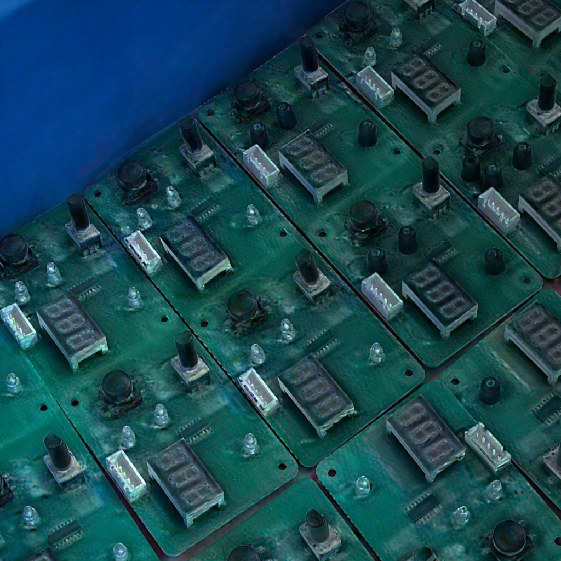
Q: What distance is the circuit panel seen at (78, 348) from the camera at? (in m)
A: Estimated at 0.421 meters.
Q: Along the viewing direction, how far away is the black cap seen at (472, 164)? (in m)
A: Around 0.443 meters.
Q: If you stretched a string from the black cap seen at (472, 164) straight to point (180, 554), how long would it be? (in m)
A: It's about 0.166 meters.
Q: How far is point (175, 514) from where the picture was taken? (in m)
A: 0.397 meters, roughly.
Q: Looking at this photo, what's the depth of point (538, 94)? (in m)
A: About 0.464 meters from the camera.
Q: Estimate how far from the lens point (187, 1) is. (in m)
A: The camera is 0.439 meters from point (187, 1).
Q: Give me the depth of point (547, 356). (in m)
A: Roughly 0.402 meters.
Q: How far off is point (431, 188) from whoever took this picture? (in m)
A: That's 0.435 meters.
